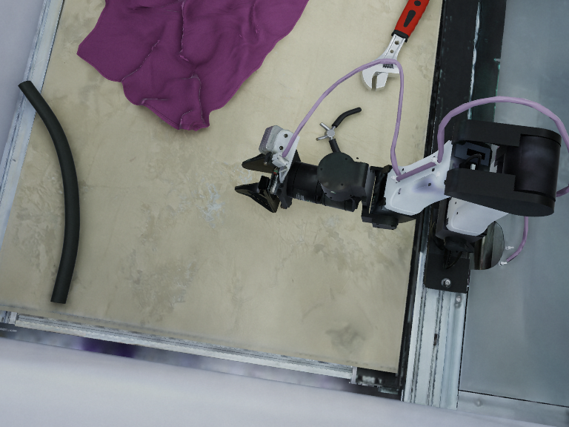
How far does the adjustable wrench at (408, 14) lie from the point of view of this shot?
Somewhere near 1236 mm.
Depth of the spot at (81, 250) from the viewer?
About 1129 mm from the camera.
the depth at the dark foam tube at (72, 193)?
I'd say 1129 mm.
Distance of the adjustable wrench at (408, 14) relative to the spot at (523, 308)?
Around 573 mm, point to point.
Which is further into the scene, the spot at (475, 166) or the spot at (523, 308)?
The farther one is the spot at (523, 308).
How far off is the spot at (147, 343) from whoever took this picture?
1121 mm or so.
